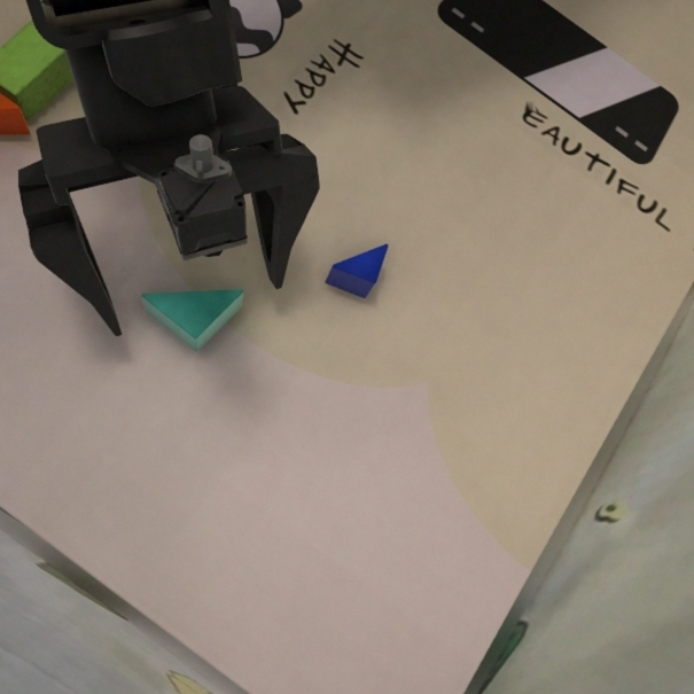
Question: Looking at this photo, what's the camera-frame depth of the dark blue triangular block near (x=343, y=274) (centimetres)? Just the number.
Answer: 41

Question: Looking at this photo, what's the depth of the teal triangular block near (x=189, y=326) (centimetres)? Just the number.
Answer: 38

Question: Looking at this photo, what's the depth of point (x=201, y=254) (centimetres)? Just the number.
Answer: 25

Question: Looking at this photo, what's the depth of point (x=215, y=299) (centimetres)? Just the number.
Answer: 38

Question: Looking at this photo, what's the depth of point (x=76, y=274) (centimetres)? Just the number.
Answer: 31

